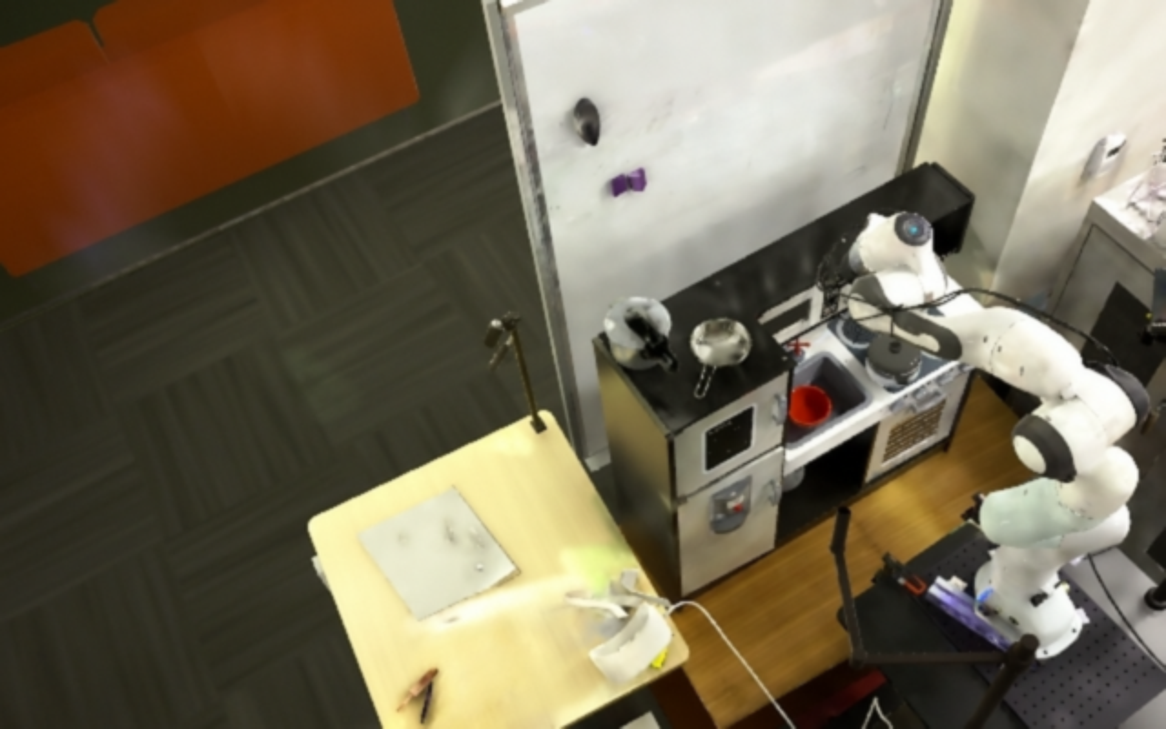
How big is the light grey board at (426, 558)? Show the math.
Physical size ≈ 26.1 cm
Edges: (388, 578), (486, 528)
Apparent size = √((486 − 388)² + (578 − 528)²) = 110 px
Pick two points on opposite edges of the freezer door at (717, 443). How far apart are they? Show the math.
Physical size ≈ 26.1 cm
Edges: (676, 467), (786, 405)
Apparent size = √((786 − 676)² + (467 − 405)²) = 126 px
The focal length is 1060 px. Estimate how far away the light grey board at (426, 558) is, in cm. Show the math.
Depth = focal length × physical size ÷ apparent size = 1060 × 26.1 ÷ 110 = 251.5 cm
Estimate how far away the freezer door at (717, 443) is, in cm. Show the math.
Depth = focal length × physical size ÷ apparent size = 1060 × 26.1 ÷ 126 = 219.6 cm
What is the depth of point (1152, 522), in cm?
285.2
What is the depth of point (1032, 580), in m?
2.03
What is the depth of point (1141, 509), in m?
2.87
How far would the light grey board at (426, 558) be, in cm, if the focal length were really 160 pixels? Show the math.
Depth = focal length × physical size ÷ apparent size = 160 × 26.1 ÷ 110 = 38.0 cm
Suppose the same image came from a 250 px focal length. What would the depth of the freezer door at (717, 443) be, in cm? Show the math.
Depth = focal length × physical size ÷ apparent size = 250 × 26.1 ÷ 126 = 51.8 cm
